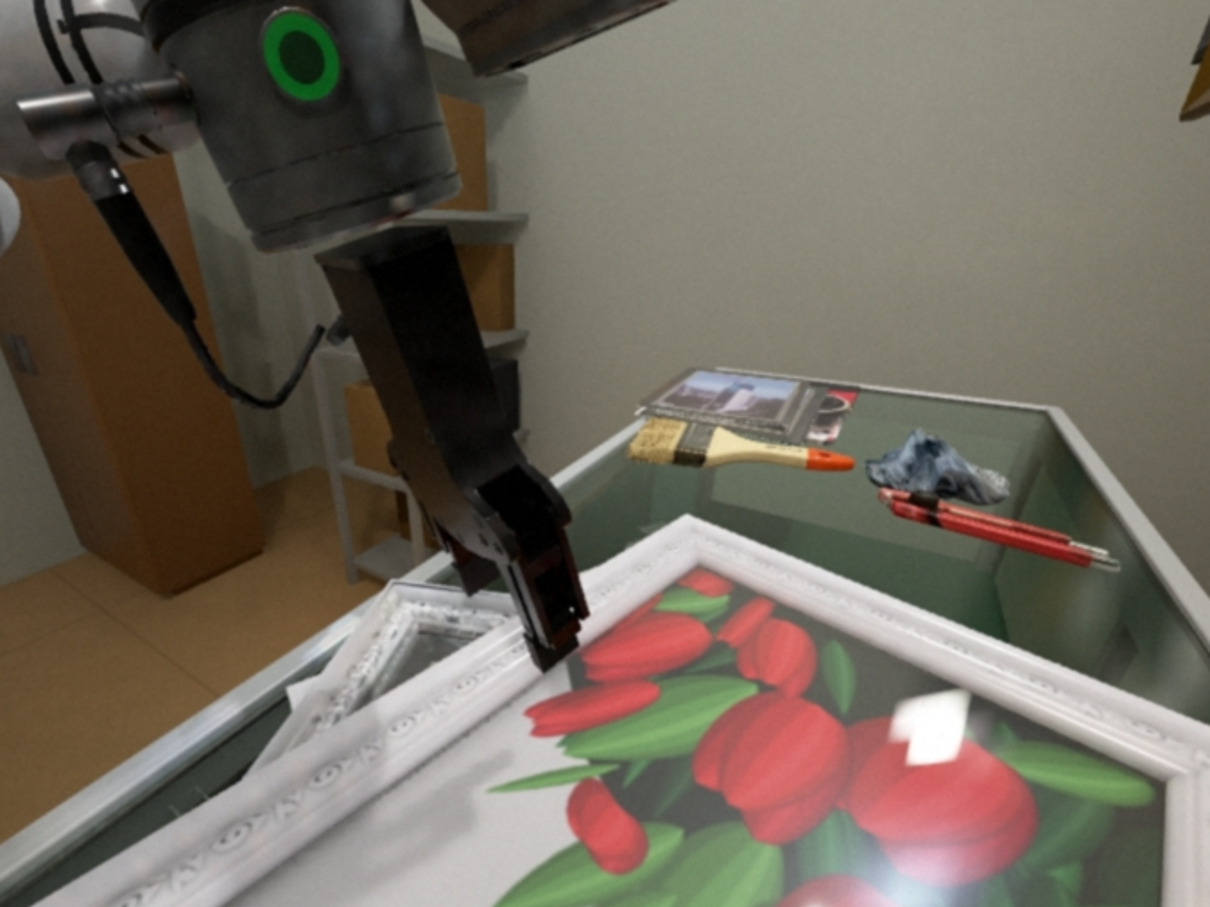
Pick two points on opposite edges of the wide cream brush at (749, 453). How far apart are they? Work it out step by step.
Physical size ≈ 22.7 cm
Endpoints: (636, 437), (852, 468)
Apparent size = sqrt((852 - 636)^2 + (468 - 437)^2) = 218 px
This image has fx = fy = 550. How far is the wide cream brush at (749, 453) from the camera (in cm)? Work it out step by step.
Distance from the camera = focal length * physical size / apparent size = 550 * 22.7 / 218 = 57.3 cm
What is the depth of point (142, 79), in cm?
11.0
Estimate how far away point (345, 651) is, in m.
0.28
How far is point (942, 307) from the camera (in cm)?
147.3
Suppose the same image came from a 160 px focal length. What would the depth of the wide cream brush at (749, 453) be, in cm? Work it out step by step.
Distance from the camera = focal length * physical size / apparent size = 160 * 22.7 / 218 = 16.7 cm
